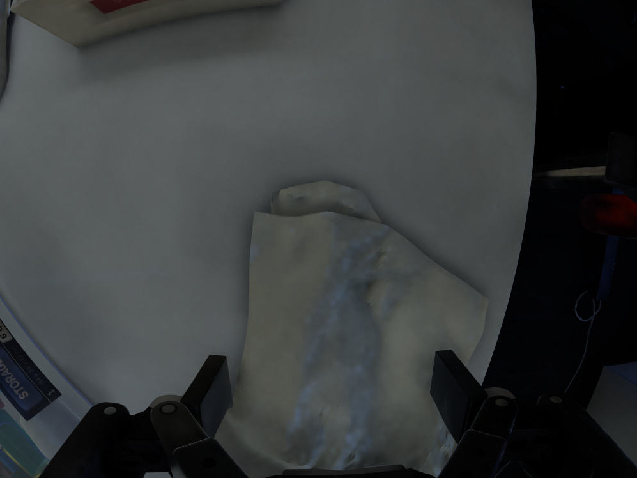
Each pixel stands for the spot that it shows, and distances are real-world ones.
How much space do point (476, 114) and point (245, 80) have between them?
0.12 metres

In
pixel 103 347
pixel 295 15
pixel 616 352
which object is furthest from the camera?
pixel 616 352

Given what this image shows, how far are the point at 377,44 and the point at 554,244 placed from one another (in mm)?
1100

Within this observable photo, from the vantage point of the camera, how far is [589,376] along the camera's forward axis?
94.6 cm

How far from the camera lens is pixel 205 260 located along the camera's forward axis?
0.16 metres

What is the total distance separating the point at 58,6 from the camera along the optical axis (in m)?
0.10

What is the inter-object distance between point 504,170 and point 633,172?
0.251 feet

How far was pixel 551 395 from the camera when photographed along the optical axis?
79mm

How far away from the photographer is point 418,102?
15.0cm

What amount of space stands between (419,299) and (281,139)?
103mm

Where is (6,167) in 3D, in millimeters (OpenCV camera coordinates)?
(-213, -49, 150)

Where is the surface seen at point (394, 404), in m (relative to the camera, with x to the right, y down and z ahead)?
(0.040, 0.087, 0.155)

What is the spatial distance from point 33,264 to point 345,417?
0.690ft

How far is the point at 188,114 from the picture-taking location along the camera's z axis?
0.15 m

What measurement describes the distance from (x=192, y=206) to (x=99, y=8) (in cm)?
11.9

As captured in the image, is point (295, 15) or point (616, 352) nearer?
point (295, 15)

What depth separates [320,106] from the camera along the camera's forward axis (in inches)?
5.91

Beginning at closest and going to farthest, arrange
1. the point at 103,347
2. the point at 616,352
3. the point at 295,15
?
the point at 295,15, the point at 103,347, the point at 616,352

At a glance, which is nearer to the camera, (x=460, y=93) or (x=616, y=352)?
(x=460, y=93)

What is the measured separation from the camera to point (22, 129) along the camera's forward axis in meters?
0.15

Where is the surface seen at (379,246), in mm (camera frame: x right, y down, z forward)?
(28, 3, 150)

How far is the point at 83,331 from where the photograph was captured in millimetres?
164

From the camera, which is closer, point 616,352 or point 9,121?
point 9,121
